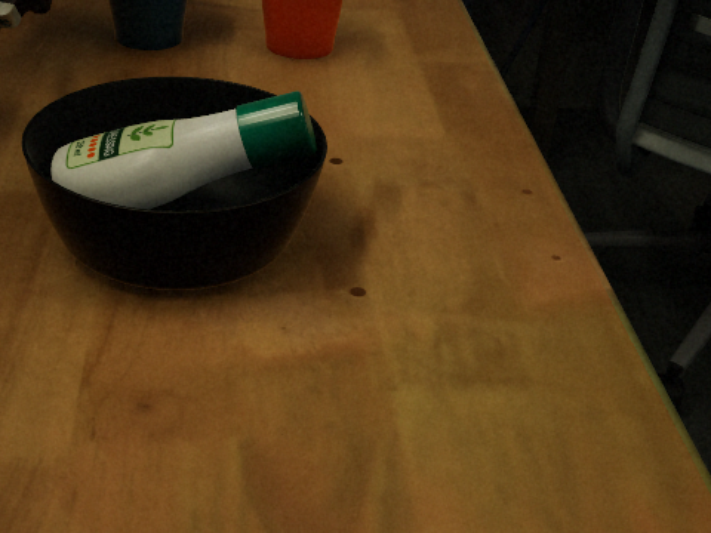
**Question:** Which sits in front relative to the camera, the chair located at [710, 108] or pixel [31, 412]?
**Answer:** pixel [31, 412]

**Question:** How far off is the white bottle located at [172, 163] from whoever took this picture? I need it in cm.
**Answer:** 58.9 centimetres

**Question:** Depth check: is pixel [319, 131] in front of pixel [643, 119] from the camera's point of view?
**Answer:** yep

**Question:** What distance separates pixel [71, 64] from the camera? I need it in cm.
**Answer:** 84.6 centimetres

**Question:** Is pixel [682, 24] nearer to the camera than pixel [399, 210], or the other way round?
**Answer:** pixel [399, 210]

